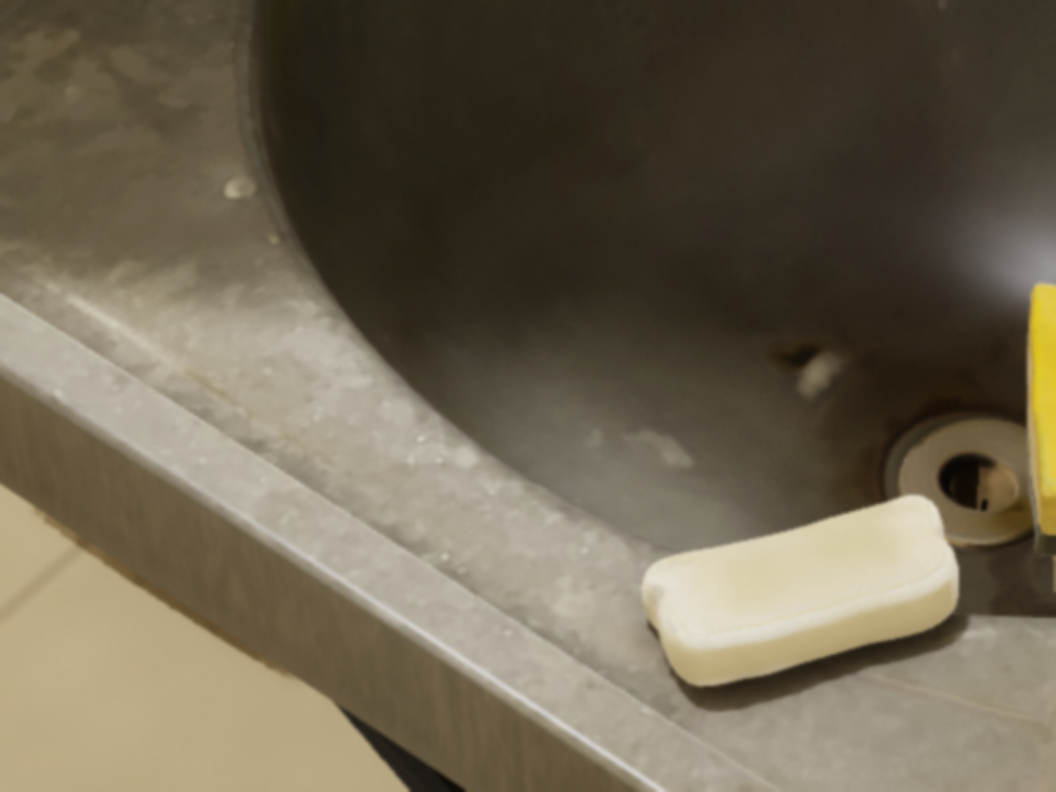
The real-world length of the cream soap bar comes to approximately 0.09 m.
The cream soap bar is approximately 0.04 m in width.
